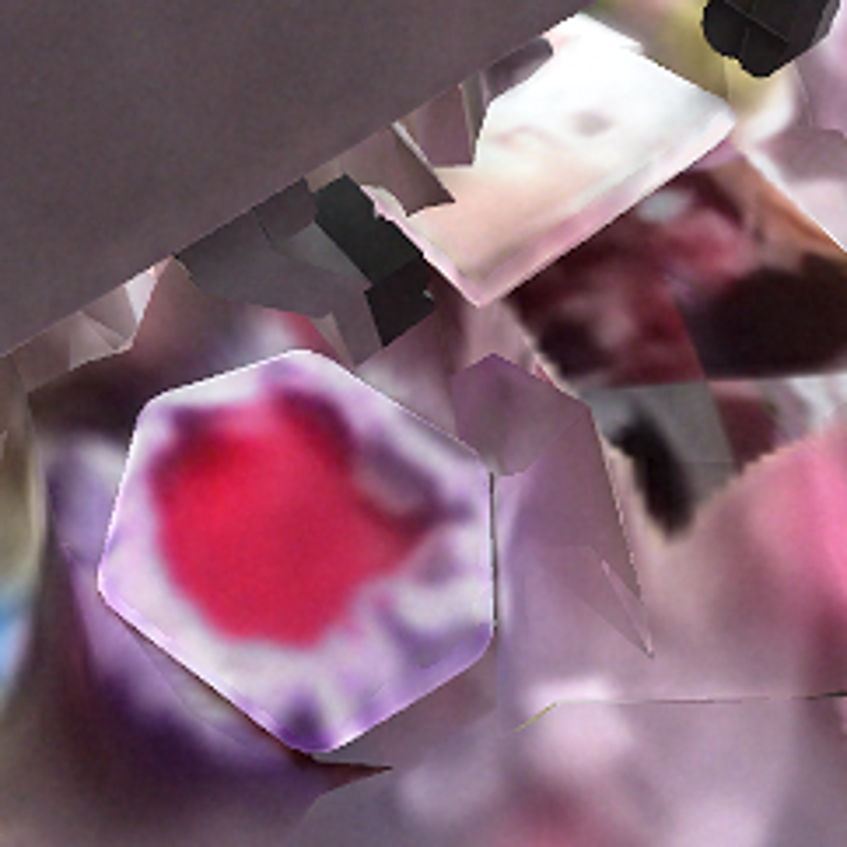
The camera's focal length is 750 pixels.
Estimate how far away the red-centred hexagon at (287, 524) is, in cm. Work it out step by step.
Physical span ~ 6.1 cm
Endpoints: (140, 410), (468, 666)
Span in the image = sqrt((468 - 140)**2 + (666 - 410)**2) = 416 px
Depth = focal length * physical span / span in the image = 750 * 6.1 / 416 = 11.0 cm
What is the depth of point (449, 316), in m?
0.13
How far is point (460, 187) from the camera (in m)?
0.13
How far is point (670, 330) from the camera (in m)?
0.12
